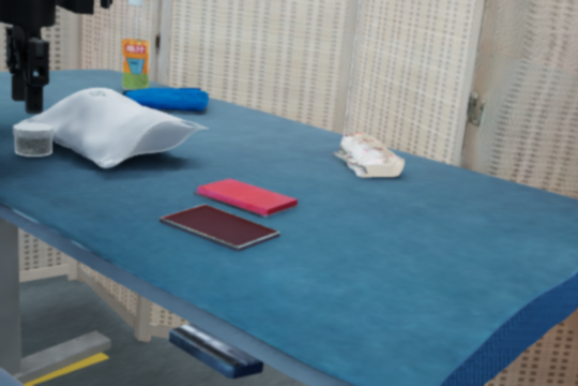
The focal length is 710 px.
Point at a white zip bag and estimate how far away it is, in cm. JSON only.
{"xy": [136, 127], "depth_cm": 100.4}
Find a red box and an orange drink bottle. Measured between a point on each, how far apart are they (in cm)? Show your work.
Red box: at (262, 202), depth ≈ 91.7 cm
Orange drink bottle: at (138, 57), depth ≈ 156.5 cm
Offset in the image plane ≈ 46.8 cm
Depth offset = 156.5 - 91.7 = 64.8 cm
Total distance = √(offset in the image plane² + depth offset²) = √(46.8² + 64.8²) = 79.9 cm
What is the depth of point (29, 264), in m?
2.173
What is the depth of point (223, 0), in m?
1.682
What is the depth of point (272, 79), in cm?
170.9
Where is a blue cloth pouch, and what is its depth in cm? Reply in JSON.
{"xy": [162, 95], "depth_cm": 147.9}
